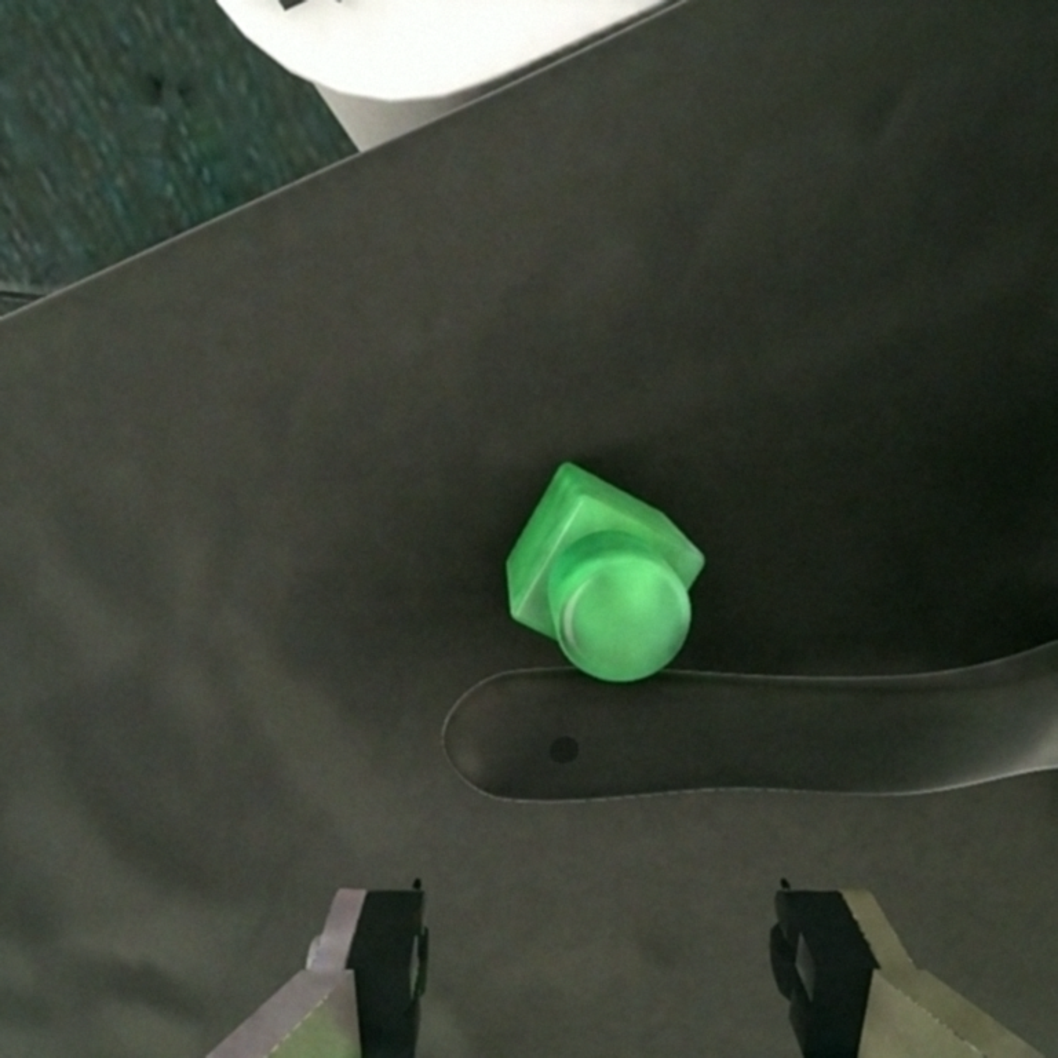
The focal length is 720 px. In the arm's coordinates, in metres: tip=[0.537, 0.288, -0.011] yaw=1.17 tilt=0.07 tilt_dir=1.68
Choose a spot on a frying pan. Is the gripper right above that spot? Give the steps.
Frying pan: at (897, 717)
Spot straight below the gripper: (577, 800)
Error right in the image ≈ 0.068 m
Error up in the image ≈ 0.019 m
Image right, in the arm's axes = (cos(yaw), sin(yaw)) = (cos(1.17), sin(1.17)) = (0.390, 0.921)
Image up, in the arm's axes = (-sin(yaw), cos(yaw)) = (-0.921, 0.390)
Move = error right * image right + error up * image up = 0.068 * (0.390, 0.921) + 0.019 * (-0.921, 0.390) = (0.009, 0.070) m
Goal = tip + move = (0.537, 0.288) + (0.009, 0.070) = (0.546, 0.358) m
Length of the move = sqrt(0.009^2 + 0.070^2) = 0.071 m
Lined up (within 0.02 m)? 0.071 >= 0.02, so no
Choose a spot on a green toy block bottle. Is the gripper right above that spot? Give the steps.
Green toy block bottle: at (619, 612)
Spot straight below the gripper: (577, 800)
Error right in the image ≈ 0.006 m
Error up in the image ≈ 0.048 m
Image right, in the arm's axes = (cos(yaw), sin(yaw)) = (cos(1.17), sin(1.17)) = (0.390, 0.921)
Image up, in the arm's axes = (-sin(yaw), cos(yaw)) = (-0.921, 0.390)
Move = error right * image right + error up * image up = 0.006 * (0.390, 0.921) + 0.048 * (-0.921, 0.390) = (-0.042, 0.024) m
Goal = tip + move = (0.537, 0.288) + (-0.042, 0.024) = (0.495, 0.312) m
Length of the move = sqrt((-0.042)^2 + 0.024^2) = 0.048 m
Lined up (within 0.02 m)? 0.048 >= 0.02, so no
